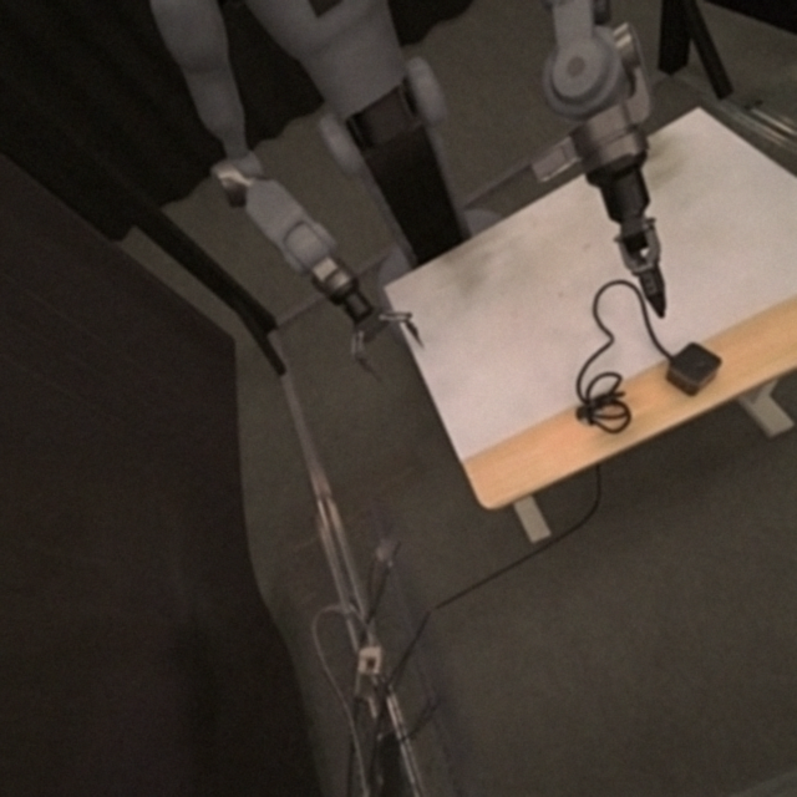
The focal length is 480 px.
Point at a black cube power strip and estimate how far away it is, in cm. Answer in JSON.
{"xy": [683, 366], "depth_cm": 80.2}
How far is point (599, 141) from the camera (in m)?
0.560
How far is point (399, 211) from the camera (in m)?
1.261
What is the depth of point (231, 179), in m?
1.066
